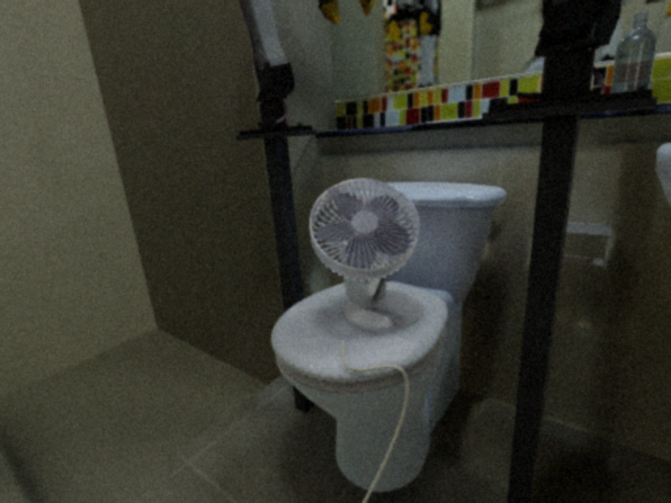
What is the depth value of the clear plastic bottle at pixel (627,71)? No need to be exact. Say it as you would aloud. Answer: Seventy-five centimetres
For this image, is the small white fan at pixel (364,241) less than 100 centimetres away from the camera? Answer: Yes
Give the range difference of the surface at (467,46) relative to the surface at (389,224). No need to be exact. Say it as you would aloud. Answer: Twenty-eight centimetres
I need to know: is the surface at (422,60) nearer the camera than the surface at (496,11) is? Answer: No
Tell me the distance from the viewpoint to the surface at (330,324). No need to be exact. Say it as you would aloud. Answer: Seventy-nine centimetres
